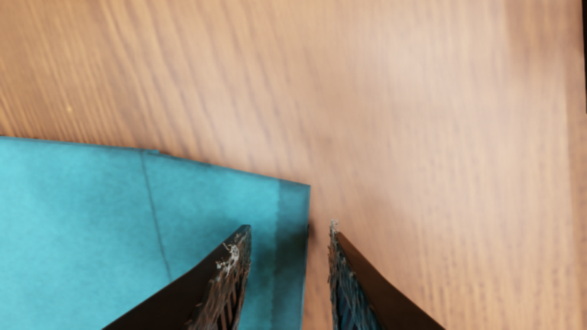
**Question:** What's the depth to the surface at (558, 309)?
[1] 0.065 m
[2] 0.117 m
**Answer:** [2] 0.117 m

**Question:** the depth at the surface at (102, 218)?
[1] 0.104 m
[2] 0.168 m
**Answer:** [1] 0.104 m

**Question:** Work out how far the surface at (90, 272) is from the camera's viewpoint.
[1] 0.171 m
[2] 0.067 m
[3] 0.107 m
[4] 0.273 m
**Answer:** [3] 0.107 m

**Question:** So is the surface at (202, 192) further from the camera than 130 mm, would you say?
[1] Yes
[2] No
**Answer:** [2] No

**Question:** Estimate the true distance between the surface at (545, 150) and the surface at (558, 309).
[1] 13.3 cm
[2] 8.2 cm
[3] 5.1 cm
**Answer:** [2] 8.2 cm

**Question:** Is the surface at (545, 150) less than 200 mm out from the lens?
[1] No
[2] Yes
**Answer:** [2] Yes

